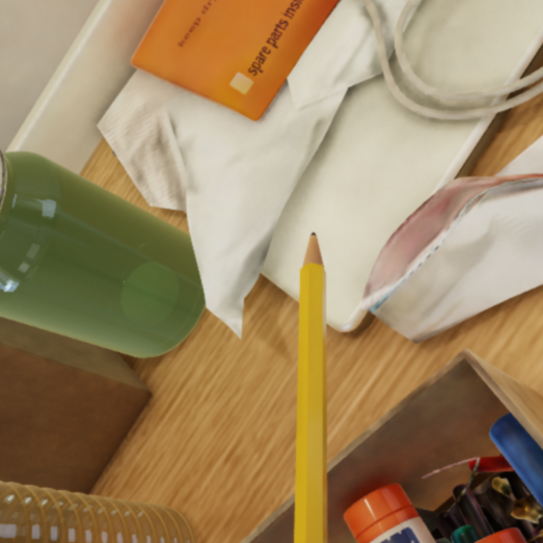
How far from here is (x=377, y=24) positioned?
41.9 cm

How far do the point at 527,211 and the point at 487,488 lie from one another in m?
0.124

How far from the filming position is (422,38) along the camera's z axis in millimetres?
411

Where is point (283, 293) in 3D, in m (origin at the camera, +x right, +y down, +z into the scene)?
(0.007, 0.013, 0.425)

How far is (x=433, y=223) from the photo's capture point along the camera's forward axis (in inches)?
12.95

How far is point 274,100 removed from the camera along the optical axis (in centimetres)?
45.9

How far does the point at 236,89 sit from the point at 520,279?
0.744ft

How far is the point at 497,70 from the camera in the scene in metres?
0.374

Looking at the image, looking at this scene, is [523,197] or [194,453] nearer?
[523,197]

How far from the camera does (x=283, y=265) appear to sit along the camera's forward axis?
1.349 feet

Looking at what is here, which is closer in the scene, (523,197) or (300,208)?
(523,197)

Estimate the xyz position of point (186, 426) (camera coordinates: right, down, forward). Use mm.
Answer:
(-52, 95, 434)

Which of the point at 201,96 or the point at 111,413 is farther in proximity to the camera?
the point at 201,96

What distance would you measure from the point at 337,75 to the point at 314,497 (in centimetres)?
31.9

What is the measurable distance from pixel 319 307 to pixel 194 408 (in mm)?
261

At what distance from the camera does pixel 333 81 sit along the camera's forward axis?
0.429 meters

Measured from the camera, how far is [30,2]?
0.528m

